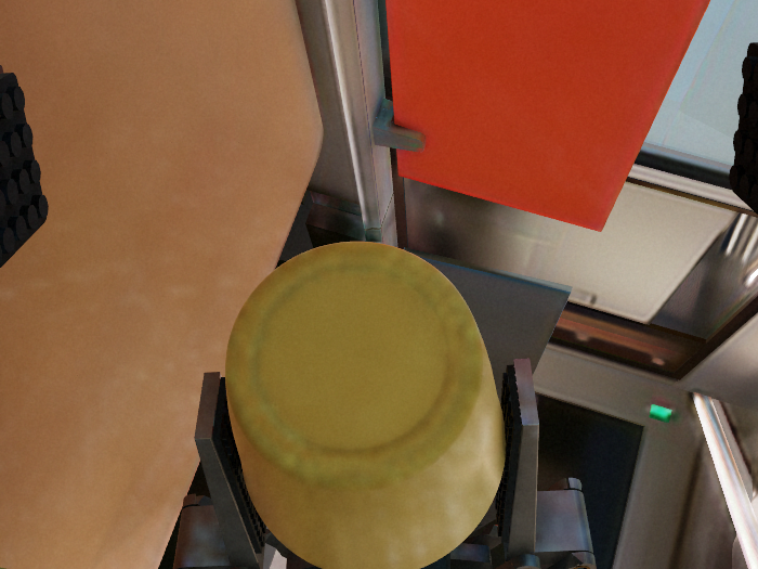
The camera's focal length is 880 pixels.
Input: how much to move the arm left or right and up or down so it lines up with the yellow plastic cup located at x=358, y=336
I need it in cm.
Output: 0.6 to the left, 5.5 down
Input: Please give the horizontal and the vertical move that line up the jaws with point x=310, y=299. I need it in cm.
Output: 1.7 to the left, 5.0 down
Input: Estimate the sideways and vertical offset of point x=504, y=384 from the gripper's line of sight. I need it in cm.
Output: 3.2 to the right, 10.1 down
Input: The gripper tips — how far from point x=319, y=400? I need it in cm. Digits only.
Output: 6.9
Input: How far must the end effector move forward until its tips are level with the yellow plastic cup located at x=358, y=336? I need it in cm. Digits only.
Output: 2.9
Input: How far ahead along the tool axis is point x=310, y=299 from the TCP? I need it in cm. Digits only.
Output: 3.5
